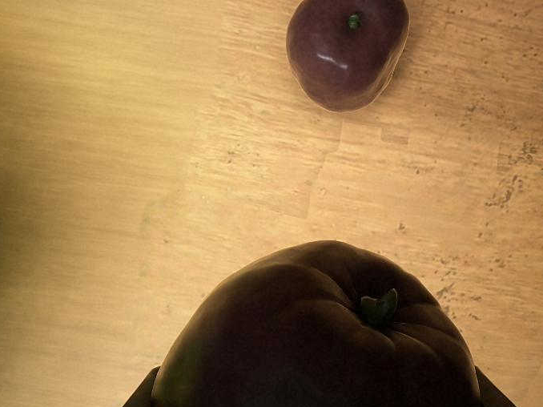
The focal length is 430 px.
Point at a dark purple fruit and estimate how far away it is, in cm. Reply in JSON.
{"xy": [345, 58], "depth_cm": 19.2}
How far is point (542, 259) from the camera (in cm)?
24.5
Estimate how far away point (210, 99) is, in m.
0.25
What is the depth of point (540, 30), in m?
0.25
